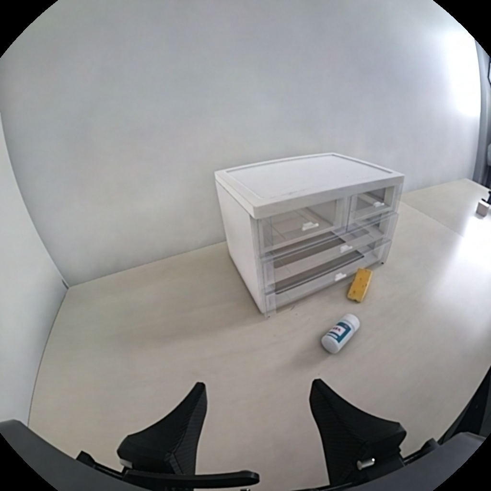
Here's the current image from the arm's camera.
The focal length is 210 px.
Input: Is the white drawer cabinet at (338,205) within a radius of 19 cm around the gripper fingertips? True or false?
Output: False.
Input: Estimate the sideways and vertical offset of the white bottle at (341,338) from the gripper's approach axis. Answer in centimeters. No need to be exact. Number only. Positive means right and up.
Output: [15, -7]
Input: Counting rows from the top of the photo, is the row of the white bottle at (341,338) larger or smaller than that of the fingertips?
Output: Smaller.
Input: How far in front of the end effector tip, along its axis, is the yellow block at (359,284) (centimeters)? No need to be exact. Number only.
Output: 28
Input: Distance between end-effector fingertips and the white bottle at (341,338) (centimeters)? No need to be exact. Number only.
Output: 24
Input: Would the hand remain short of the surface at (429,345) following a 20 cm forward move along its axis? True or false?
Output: False.
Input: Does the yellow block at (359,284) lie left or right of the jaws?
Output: right
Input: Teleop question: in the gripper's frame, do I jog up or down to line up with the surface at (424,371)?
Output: down
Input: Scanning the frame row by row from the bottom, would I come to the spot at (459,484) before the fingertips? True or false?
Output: True.
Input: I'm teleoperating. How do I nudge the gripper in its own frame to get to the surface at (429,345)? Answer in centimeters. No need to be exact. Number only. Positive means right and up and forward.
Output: [34, -10, 14]
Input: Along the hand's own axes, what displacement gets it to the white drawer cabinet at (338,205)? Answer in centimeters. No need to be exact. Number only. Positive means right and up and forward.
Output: [14, 14, 22]
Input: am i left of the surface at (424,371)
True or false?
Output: True.
